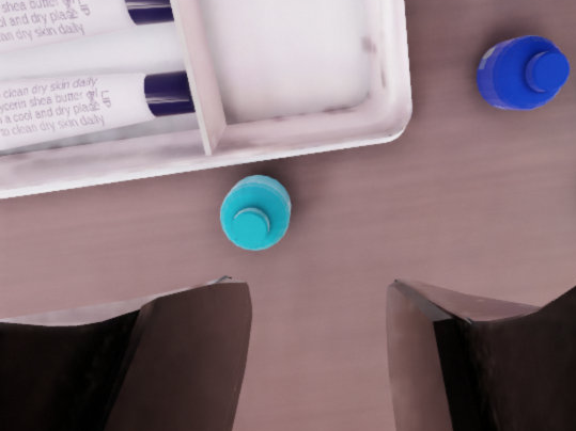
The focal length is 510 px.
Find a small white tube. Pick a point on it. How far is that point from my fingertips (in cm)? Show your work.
Where the fingertips would meet: pixel (313, 274), depth: about 11.1 cm
Small white tube: pixel (36, 111), depth: about 18.6 cm
Forward = object depth - fingertip depth = 18.6 - 11.1 = 7.5 cm
Right of the fingertips: about -10.5 cm
Down from the fingertips: about -5.5 cm
Total distance = sqrt(forward^2 + right^2 + down^2) = sqrt(7.5^2 + (-10.5)^2 + (-5.5)^2) = 14.0 cm
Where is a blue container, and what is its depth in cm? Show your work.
Pixel: (498, 72)
Opposite edges: (517, 109), (520, 37)
Span in the image = sqrt((520 - 517)^2 + (109 - 37)^2) = 72 px
True span: about 2.5 cm
Depth = focal length * true span / span in the image = 510 * 2.5 / 72 = 17.7 cm
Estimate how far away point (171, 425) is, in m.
0.067
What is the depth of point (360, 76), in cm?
20.1
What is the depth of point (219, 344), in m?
0.089
